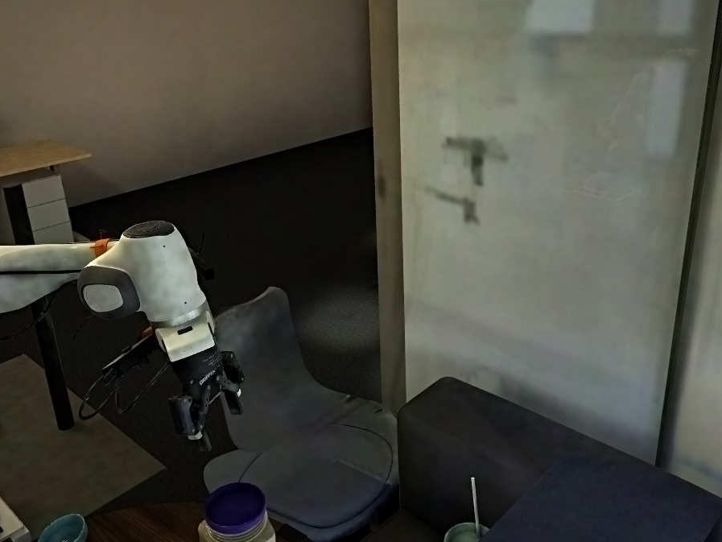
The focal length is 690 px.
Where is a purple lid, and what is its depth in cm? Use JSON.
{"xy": [242, 502], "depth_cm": 108.0}
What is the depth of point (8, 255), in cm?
107.8
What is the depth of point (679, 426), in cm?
188.9
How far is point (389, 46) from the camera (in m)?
2.250
